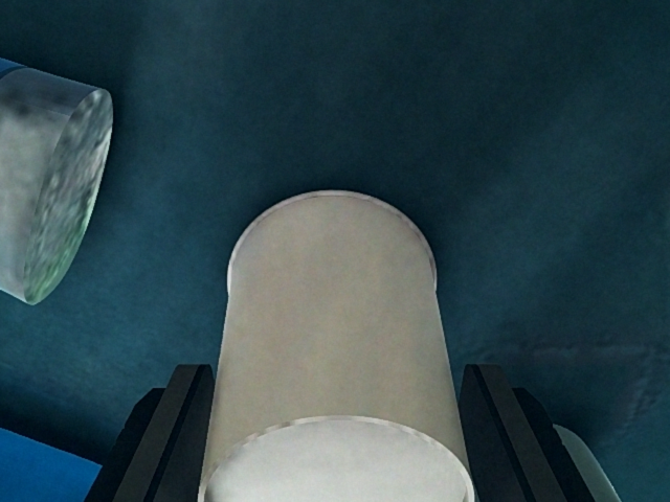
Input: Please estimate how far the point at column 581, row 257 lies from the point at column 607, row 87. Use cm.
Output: 5.6 cm
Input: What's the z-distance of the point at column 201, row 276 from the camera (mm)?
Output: 155 mm
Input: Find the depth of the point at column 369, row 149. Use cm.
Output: 13.6 cm
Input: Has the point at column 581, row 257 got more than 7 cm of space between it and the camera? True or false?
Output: True
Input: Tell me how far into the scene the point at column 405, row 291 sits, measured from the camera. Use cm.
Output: 10.9 cm
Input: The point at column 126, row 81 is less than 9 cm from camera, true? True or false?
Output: False
